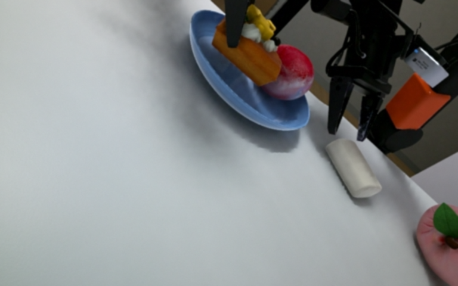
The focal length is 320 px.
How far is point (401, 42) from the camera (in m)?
0.417
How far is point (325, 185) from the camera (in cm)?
40.2
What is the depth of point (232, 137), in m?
0.331
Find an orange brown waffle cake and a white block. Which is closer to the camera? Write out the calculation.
Orange brown waffle cake: at (266, 66), depth ≈ 35.4 cm
White block: at (347, 157), depth ≈ 43.7 cm
Depths: 35.4 < 43.7
Closer to the camera: orange brown waffle cake
